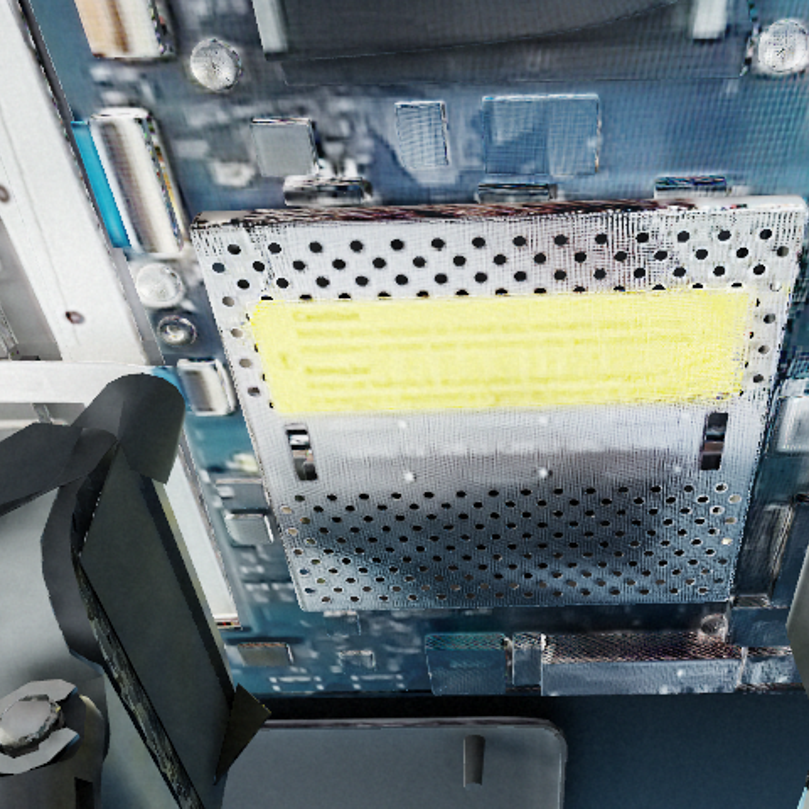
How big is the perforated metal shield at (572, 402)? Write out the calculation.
Physical span ≈ 7.7 cm
Opposite edges: (242, 412), (770, 397)
Span in the image = √((770 − 242)² + (412 − 397)²) = 528 px
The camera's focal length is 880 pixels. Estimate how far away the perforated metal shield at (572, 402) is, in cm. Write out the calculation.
Distance = focal length × physical span / span in the image = 880 × 7.7 / 528 = 12.8 cm
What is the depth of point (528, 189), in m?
0.11
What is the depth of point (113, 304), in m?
0.13
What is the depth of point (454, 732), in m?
0.22
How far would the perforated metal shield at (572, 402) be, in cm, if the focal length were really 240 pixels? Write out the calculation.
Distance = focal length × physical span / span in the image = 240 × 7.7 / 528 = 3.5 cm
